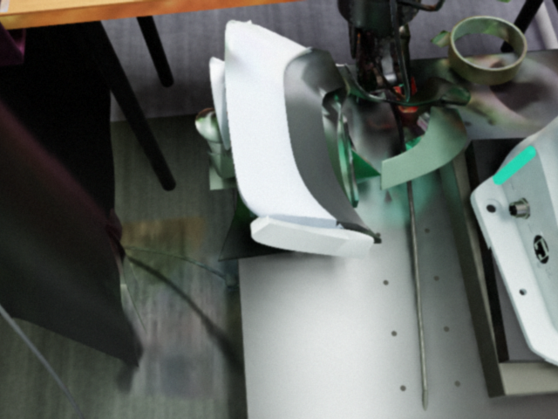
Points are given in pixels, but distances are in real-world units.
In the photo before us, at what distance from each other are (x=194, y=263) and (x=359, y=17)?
3.409 feet

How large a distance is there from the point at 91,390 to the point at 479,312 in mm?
1095

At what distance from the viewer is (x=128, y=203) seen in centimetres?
151.5

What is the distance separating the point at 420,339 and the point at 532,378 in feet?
0.321

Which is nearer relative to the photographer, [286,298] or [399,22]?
[399,22]

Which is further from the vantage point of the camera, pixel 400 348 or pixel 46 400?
pixel 46 400

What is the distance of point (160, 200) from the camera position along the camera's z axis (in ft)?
4.976

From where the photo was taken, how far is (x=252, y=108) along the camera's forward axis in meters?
0.396

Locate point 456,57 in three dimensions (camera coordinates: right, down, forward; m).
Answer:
(0.196, -0.169, 0.624)

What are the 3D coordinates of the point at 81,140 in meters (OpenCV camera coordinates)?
(-0.461, -0.160, 1.283)

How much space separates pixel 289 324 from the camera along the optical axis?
54.1 centimetres

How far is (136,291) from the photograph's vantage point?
1421mm

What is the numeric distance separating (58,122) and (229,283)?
54.7 cm

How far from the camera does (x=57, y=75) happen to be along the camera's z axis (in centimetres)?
118.2

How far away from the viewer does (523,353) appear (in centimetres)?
46.0

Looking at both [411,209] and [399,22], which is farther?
[411,209]

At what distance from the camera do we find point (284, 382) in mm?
521
